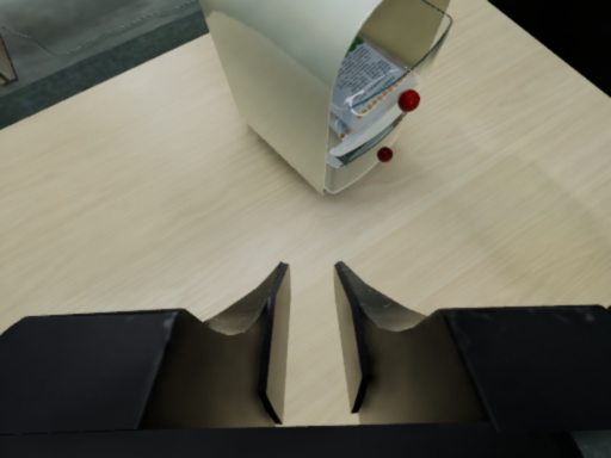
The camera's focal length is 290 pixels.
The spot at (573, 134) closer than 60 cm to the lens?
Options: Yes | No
Yes
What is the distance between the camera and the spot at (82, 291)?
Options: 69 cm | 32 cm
32 cm
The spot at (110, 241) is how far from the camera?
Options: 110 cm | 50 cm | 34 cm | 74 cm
34 cm
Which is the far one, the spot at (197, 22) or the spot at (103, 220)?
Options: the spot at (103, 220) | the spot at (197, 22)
the spot at (197, 22)
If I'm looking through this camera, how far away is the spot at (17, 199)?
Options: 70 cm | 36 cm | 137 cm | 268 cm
36 cm
